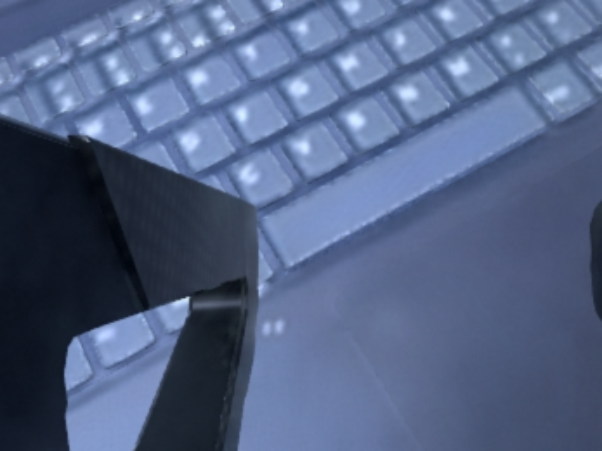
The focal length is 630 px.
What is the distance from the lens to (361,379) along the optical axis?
176 millimetres

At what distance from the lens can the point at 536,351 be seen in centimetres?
17.5

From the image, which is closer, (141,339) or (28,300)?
(28,300)

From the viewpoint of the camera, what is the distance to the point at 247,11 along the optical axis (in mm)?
207

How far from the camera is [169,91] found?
200mm

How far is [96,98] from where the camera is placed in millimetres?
203

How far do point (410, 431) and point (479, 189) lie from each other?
2.83 inches

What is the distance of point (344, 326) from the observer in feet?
0.590

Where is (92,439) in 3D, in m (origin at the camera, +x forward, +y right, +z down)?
(0.176, -0.055, 0.057)

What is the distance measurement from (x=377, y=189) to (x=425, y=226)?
18mm

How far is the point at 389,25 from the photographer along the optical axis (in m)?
0.202

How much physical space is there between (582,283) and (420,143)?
0.203ft

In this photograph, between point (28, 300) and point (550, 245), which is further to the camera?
point (550, 245)

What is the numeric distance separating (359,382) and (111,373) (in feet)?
0.225

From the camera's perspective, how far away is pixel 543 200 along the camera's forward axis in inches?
7.32

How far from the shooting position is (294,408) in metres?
0.175

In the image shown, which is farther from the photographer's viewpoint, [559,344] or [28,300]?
[559,344]

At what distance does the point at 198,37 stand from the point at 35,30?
0.056 meters

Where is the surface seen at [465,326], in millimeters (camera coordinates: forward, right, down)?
(178, 47, 28)

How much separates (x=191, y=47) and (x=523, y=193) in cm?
11.6

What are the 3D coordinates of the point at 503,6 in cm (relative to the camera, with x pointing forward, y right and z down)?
(20.2, 6.8, -7.3)
